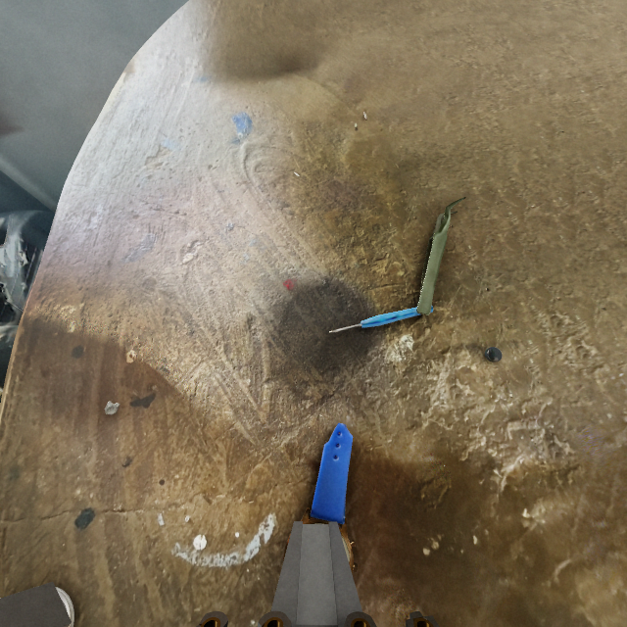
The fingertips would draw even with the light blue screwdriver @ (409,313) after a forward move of 45 millimetres.
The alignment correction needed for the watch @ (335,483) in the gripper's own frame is 12 millimetres to the right and 22 millimetres up.
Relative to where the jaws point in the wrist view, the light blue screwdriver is 128 millimetres up.
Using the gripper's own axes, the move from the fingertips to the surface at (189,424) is 84 millimetres to the left, 52 millimetres up and 37 millimetres forward.
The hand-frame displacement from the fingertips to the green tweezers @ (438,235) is 98 millimetres to the right, 192 millimetres up and 52 millimetres forward.
